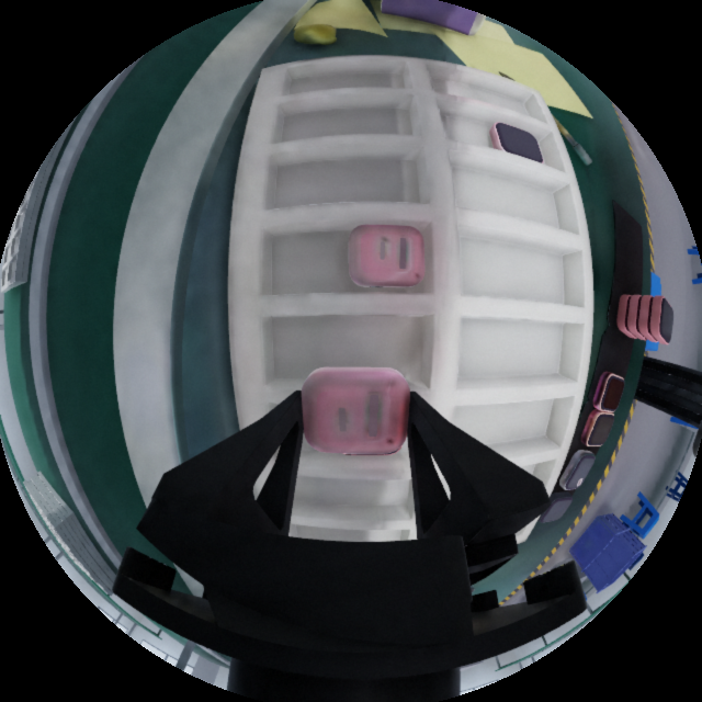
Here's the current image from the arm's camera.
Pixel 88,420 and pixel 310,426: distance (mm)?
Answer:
around 401 millimeters
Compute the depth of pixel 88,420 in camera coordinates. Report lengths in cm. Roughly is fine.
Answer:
around 22 centimeters
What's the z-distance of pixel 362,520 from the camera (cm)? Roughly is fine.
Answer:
around 18 centimeters
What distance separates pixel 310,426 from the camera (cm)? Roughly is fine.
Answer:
around 11 centimeters
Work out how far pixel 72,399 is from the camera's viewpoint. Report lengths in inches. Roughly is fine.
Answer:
around 8 inches
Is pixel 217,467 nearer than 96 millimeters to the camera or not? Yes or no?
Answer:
yes
